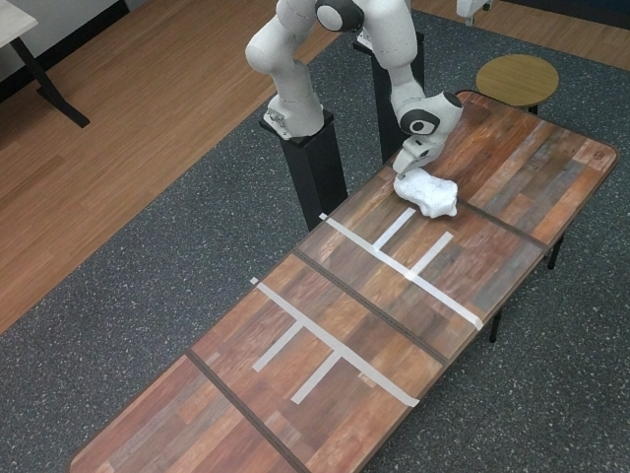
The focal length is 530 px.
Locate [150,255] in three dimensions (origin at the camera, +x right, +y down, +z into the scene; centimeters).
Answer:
(-84.6, 9.8, 268.9)

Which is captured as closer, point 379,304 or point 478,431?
point 379,304

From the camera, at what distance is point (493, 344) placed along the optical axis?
82.96 inches

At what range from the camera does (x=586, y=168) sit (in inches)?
65.16

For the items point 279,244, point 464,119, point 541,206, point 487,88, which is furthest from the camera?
point 279,244

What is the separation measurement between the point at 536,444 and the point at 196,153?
2.268 meters

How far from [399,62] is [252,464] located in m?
1.066

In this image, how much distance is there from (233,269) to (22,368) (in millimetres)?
1077

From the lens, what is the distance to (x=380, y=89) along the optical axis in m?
2.098

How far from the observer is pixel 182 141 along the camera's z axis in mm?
3162

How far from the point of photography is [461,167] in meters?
1.749

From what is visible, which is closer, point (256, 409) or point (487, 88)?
point (256, 409)

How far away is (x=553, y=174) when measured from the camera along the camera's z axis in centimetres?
166.4

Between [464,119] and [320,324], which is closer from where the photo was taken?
[320,324]

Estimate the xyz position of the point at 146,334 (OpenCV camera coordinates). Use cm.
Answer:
(-78.0, 45.2, 242.1)

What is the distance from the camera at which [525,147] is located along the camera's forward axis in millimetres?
1749

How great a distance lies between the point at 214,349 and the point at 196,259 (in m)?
1.156

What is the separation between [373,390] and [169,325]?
1338 mm

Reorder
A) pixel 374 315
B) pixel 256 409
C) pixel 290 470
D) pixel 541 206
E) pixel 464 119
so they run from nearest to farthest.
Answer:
pixel 290 470 → pixel 256 409 → pixel 374 315 → pixel 541 206 → pixel 464 119

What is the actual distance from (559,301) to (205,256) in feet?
5.317

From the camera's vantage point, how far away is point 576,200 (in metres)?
1.595

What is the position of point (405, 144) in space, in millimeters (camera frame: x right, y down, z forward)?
(263, -269, 1544)

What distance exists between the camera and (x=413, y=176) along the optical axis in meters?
1.635
